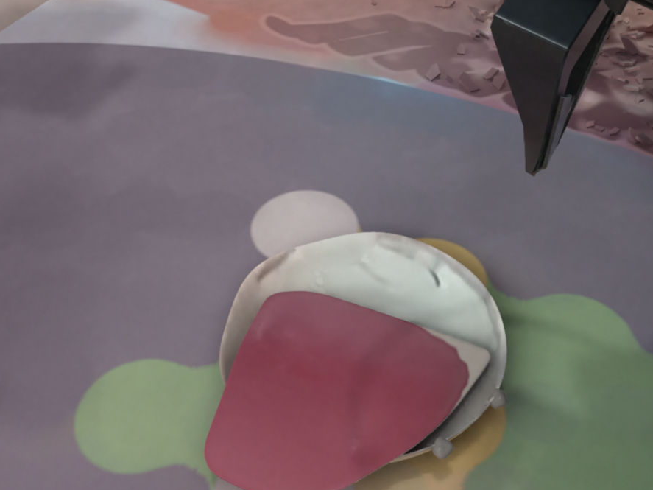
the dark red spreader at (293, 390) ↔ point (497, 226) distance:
0.187 meters
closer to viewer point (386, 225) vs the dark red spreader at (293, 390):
the dark red spreader at (293, 390)
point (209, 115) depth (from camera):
0.605 meters
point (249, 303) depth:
0.461 meters
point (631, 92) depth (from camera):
0.612 meters
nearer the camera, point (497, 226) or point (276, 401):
point (276, 401)
